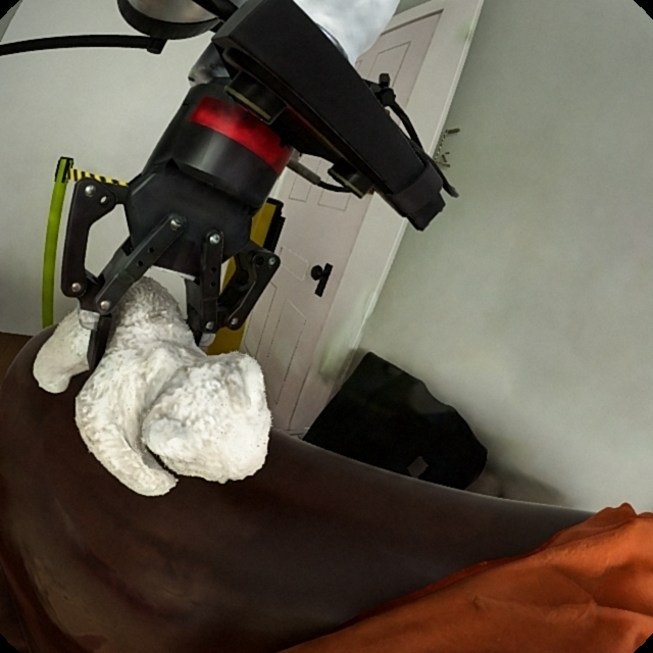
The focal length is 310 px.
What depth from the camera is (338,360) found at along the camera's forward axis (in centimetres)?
100.4

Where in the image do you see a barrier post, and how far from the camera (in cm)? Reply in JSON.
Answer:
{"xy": [68, 161], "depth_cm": 84.6}

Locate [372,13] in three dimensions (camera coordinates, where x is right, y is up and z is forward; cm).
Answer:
(2.8, 18.9, 11.7)

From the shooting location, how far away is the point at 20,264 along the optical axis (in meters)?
1.079

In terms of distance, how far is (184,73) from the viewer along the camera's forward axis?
3.669ft

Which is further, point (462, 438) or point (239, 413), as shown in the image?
point (462, 438)

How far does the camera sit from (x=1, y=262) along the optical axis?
0.996 metres

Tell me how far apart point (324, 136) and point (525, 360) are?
595mm

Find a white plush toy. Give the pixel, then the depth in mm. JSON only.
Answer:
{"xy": [182, 411], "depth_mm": 127}

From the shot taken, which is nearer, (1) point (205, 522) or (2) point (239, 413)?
(2) point (239, 413)

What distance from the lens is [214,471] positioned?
0.131 meters

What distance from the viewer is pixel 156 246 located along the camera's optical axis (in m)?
0.137

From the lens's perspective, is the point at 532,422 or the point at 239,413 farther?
the point at 532,422

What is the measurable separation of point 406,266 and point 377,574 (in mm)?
770

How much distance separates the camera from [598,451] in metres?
0.363

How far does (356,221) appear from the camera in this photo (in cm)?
103.9

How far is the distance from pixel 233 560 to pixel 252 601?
0.032 meters

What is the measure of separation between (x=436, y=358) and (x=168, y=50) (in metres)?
1.891

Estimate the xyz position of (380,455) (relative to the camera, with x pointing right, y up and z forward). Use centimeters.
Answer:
(11.7, -28.1, 62.6)
